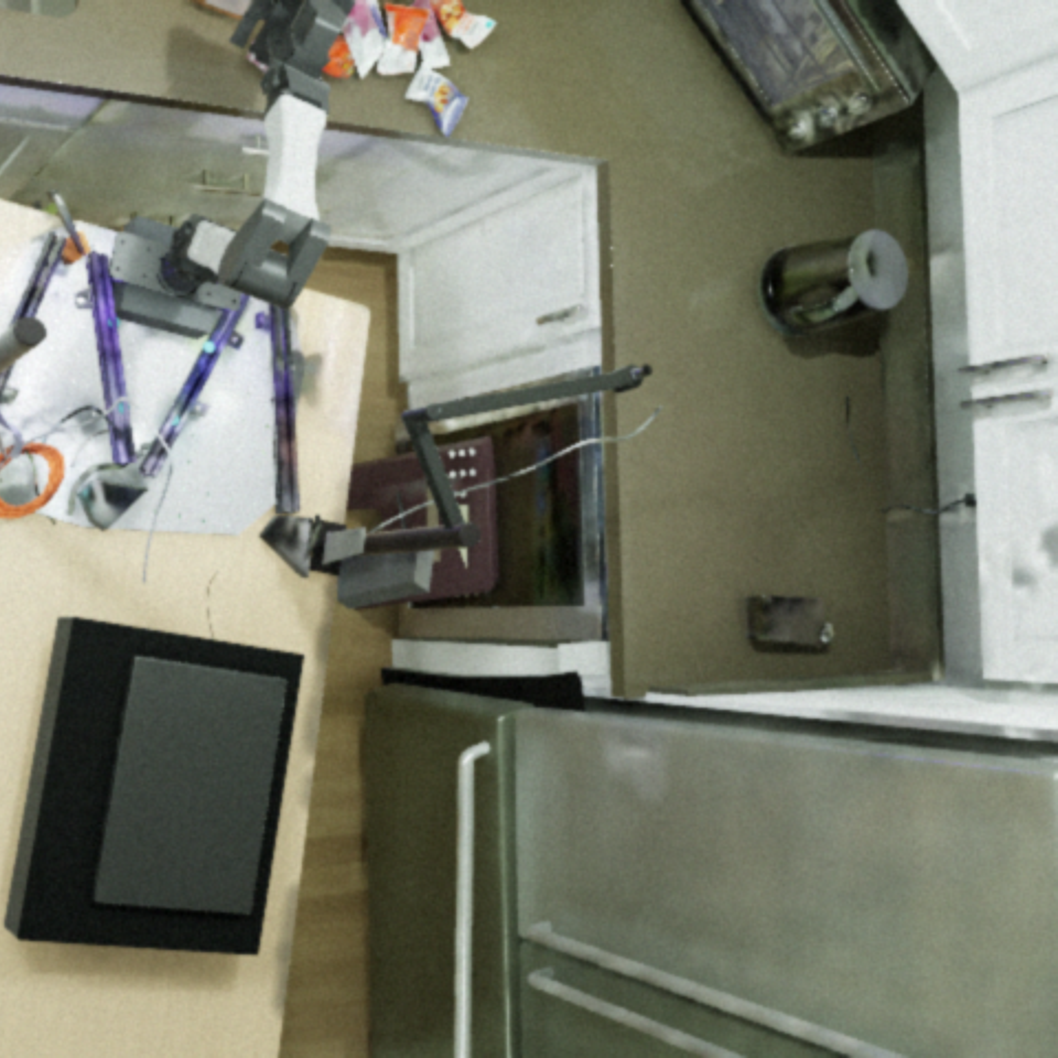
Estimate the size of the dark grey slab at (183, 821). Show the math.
True size ≈ 34.0 cm
Edge pixels: (170, 907), (208, 665)
Size in pixels = sqrt((208 - 170)^2 + (907 - 665)^2) = 245 px
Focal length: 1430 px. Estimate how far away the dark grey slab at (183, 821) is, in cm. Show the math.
Depth = focal length * true size / size in pixels = 1430 * 34.0 / 245 = 198.4 cm
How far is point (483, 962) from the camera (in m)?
2.691
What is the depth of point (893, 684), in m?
2.579
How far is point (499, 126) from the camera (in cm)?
236.3
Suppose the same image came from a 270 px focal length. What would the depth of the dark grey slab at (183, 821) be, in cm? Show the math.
Depth = focal length * true size / size in pixels = 270 * 34.0 / 245 = 37.5 cm
